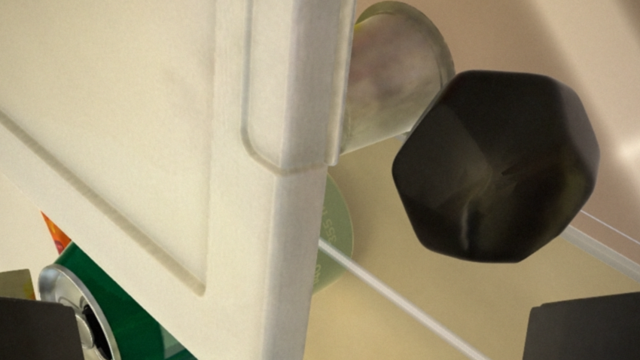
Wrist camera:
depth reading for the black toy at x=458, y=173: 24.8 cm.
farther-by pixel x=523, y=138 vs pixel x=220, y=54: 6.1 cm.
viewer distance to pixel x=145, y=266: 23.6 cm.
